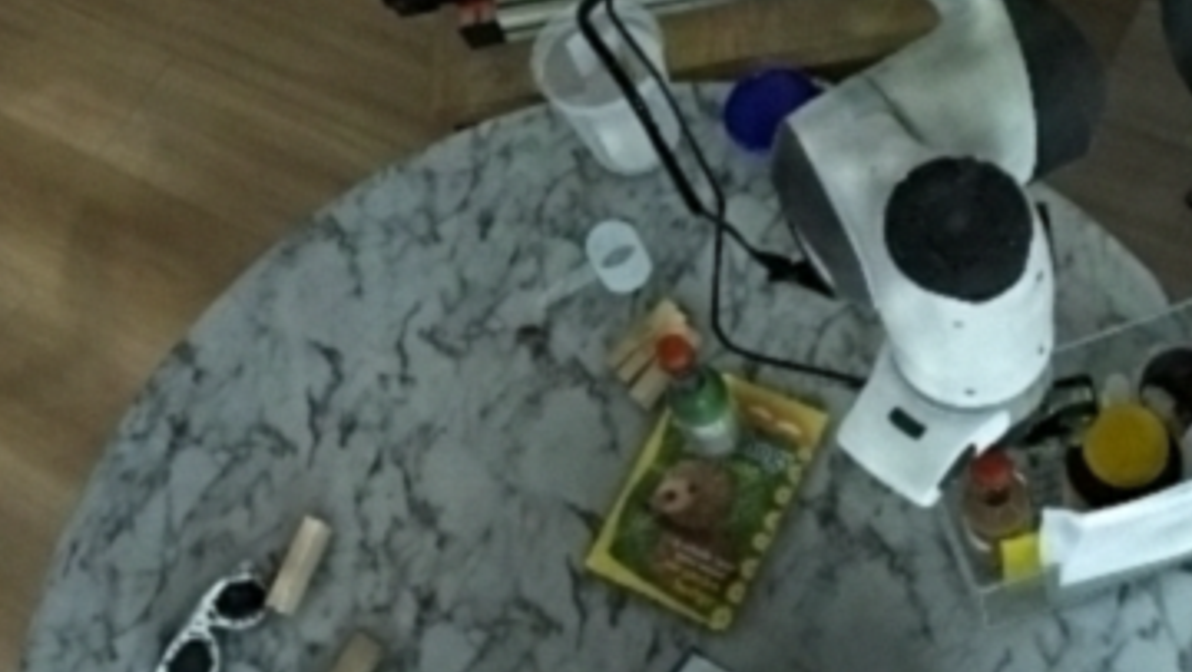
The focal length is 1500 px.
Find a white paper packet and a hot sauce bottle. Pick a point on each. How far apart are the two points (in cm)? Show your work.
White paper packet: at (1134, 534), depth ≈ 98.6 cm
Hot sauce bottle: at (1004, 521), depth ≈ 105.0 cm
Offset in the image plane ≈ 7.3 cm
Depth offset = 105.0 − 98.6 = 6.4 cm
Total distance = √(offset in the image plane² + depth offset²) = √(7.3² + 6.4²) = 9.7 cm
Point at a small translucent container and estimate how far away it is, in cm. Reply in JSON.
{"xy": [614, 240], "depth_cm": 132.5}
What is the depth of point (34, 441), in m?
2.247
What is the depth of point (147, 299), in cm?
232.8
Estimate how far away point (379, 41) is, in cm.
248.2
